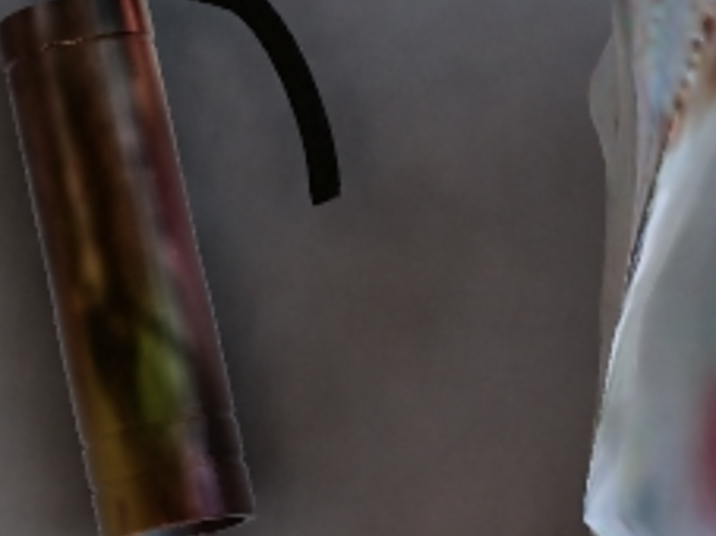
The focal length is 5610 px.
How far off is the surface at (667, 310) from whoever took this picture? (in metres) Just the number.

0.870

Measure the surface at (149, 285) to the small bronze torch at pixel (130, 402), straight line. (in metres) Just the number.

0.019

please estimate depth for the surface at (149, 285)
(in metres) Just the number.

0.908

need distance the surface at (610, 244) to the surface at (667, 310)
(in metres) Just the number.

0.019

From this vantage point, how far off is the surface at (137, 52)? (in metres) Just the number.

0.918

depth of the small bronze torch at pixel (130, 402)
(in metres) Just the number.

0.905

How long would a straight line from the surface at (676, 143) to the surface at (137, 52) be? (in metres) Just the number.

0.129

